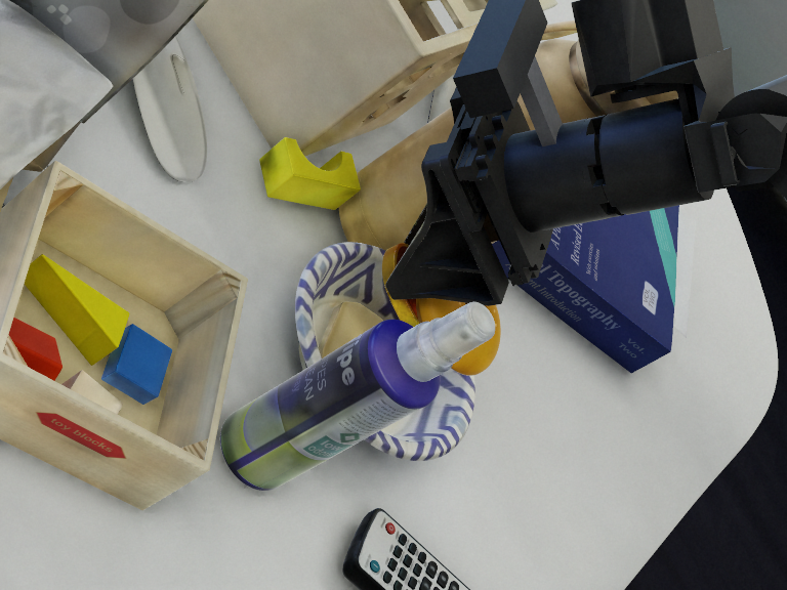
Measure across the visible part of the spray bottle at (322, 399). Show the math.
Physical size ≈ 5.0 cm
Endpoints: (305, 368), (348, 447)
Size in pixels = √((348 - 305)² + (447 - 368)²) = 90 px
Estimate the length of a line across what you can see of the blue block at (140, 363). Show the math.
Physical size ≈ 3.6 cm
Endpoints: (123, 393), (155, 339)
Size in pixels = √((155 - 123)² + (393 - 339)²) = 63 px
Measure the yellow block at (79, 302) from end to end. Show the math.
Physical size ≈ 6.4 cm
Endpoints: (40, 255), (117, 348)
Size in pixels = √((117 - 40)² + (348 - 255)²) = 121 px
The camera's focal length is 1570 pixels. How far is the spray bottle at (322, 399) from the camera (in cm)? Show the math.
Depth = focal length × physical size / size in pixels = 1570 × 5.0 / 90 = 87.2 cm
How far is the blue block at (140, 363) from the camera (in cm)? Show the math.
Depth = focal length × physical size / size in pixels = 1570 × 3.6 / 63 = 89.7 cm
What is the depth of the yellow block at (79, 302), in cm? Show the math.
Depth = focal length × physical size / size in pixels = 1570 × 6.4 / 121 = 83.0 cm
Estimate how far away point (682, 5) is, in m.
0.810
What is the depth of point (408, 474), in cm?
100.9
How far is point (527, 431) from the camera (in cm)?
111.6
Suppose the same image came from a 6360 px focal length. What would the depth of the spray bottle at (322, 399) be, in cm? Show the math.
Depth = focal length × physical size / size in pixels = 6360 × 5.0 / 90 = 353.3 cm
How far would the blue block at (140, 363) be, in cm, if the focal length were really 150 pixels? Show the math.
Depth = focal length × physical size / size in pixels = 150 × 3.6 / 63 = 8.6 cm
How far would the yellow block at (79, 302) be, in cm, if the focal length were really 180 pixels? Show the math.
Depth = focal length × physical size / size in pixels = 180 × 6.4 / 121 = 9.5 cm
